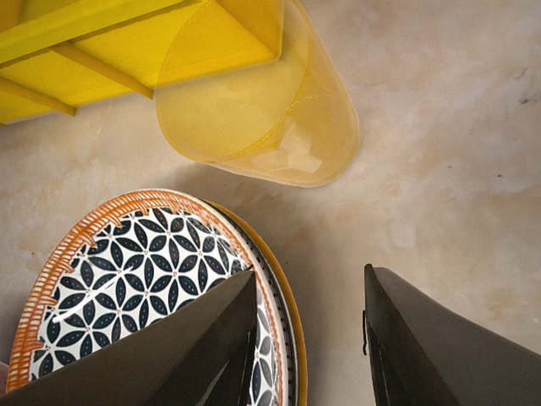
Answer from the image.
Query: if the hand moves 10 centimeters straight ahead, does it still fall short of the translucent yellow cup at x=250, y=57
Result: Yes
Query: Looking at this wrist-camera photo, should the end effector go up or down to be pointed right at the translucent yellow cup at x=250, y=57?
Result: Up
Query: sideways + vertical offset from gripper axis to the spot at x=73, y=17
Give it in cm.
Result: Left by 13.1 centimeters; up by 6.1 centimeters
Query: Moving forward 18 centimeters along where it's aimed, does the hand stay short of the spot at x=47, y=370?
Result: No
Query: wrist cam: the spot at x=47, y=370 above or below the jaws' center line, how far
Give it in cm.
Result: Down by 14.6 centimeters
Query: How far past the fingertips, in the pointing direction, is the spot at x=73, y=17? Give it in cm.
Result: 16.9 centimeters
Query: Looking at the gripper, is the translucent yellow cup at x=250, y=57 off to its left or its right?
Result: Left
